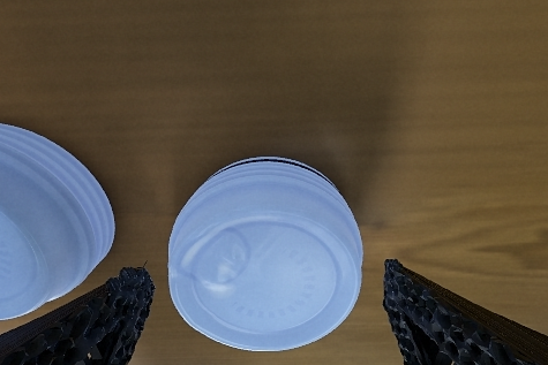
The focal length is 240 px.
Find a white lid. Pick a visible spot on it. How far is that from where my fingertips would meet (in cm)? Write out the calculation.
Where the fingertips would meet: at (265, 277), depth ≈ 9.5 cm
White lid: at (291, 260), depth ≈ 8.8 cm
Forward = object depth - fingertip depth = 8.8 - 9.5 = -0.7 cm
Right of the fingertips ≈ 1.0 cm
Down from the fingertips ≈ -0.8 cm
Straight-line distance = √(forward² + right² + down²) = √((-0.7)² + 1.0² + (-0.8)²) = 1.5 cm
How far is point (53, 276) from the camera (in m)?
0.094
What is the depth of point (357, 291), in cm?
9.0
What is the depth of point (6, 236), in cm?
8.9
